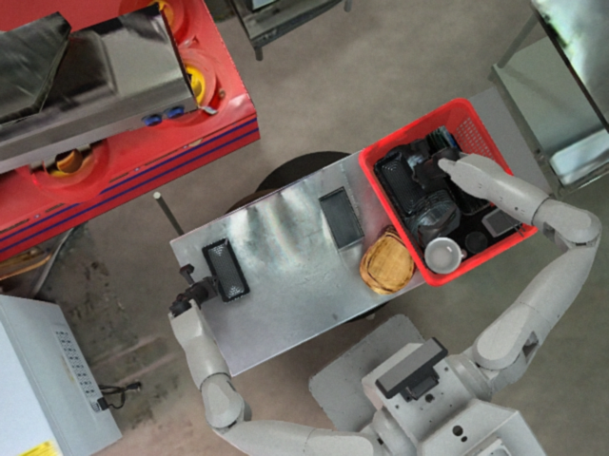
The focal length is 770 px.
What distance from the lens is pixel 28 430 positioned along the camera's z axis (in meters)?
2.484

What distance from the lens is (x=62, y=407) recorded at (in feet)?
8.859

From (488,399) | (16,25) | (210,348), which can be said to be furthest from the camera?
(16,25)

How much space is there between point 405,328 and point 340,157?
748mm

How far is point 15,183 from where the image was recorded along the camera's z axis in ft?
8.808

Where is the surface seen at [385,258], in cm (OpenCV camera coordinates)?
(27.6, 10.5, 261.4)

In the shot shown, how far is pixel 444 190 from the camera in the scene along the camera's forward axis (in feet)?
8.306

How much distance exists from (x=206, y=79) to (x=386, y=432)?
1.445m

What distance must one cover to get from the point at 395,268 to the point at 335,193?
12.80 inches

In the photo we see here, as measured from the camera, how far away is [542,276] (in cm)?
199.0

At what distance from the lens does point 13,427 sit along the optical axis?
2.485 meters

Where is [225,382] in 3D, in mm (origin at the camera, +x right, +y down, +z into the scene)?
(-220, 433, 2155)

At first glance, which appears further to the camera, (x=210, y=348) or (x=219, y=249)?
(x=219, y=249)

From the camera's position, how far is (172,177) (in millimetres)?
3274

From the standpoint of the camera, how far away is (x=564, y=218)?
2.055 metres

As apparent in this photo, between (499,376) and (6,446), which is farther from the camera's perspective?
(6,446)

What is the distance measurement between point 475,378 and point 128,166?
57.69 inches
